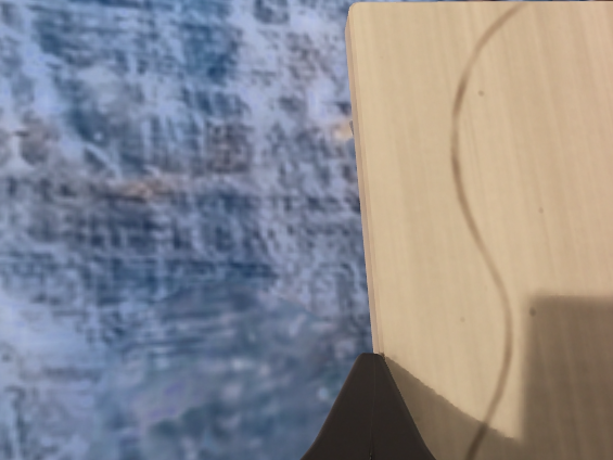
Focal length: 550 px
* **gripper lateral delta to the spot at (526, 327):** Right: 0.032 metres
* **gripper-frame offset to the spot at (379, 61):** Right: 0.001 metres, up: 0.054 metres and forward: 0.038 metres
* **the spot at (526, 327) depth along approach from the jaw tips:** 0.008 metres
